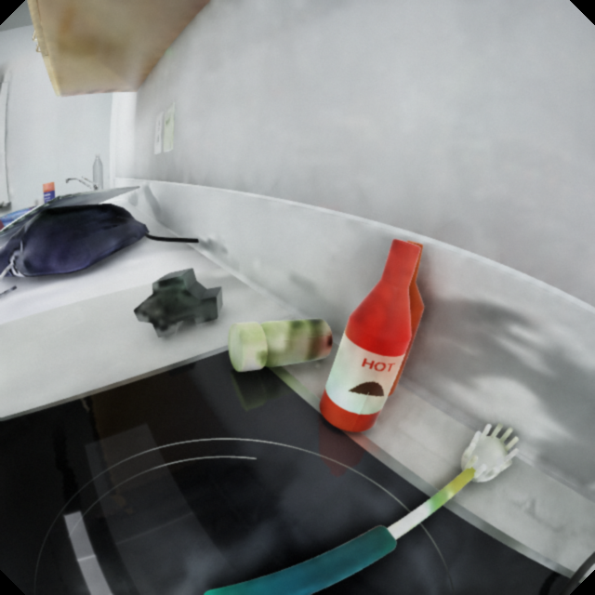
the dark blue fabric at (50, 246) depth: 263 mm.
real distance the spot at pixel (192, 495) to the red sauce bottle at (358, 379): 98 mm.
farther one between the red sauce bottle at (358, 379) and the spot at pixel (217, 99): The spot at pixel (217, 99).
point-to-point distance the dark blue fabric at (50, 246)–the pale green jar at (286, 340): 348 mm.
